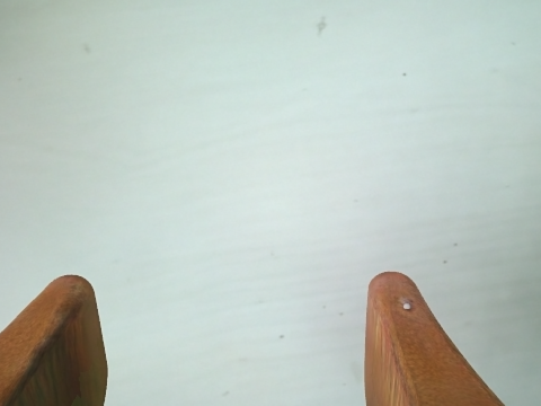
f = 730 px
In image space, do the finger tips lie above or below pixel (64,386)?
The finger tips appear above pixel (64,386) in the picture.
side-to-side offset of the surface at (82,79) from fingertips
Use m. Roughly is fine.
0.07 m to the left, roughly.
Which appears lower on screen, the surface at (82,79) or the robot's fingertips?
In the shot, the robot's fingertips appear lower than the surface at (82,79).
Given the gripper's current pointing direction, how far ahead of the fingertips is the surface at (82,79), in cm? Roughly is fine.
Looks like 18 cm.
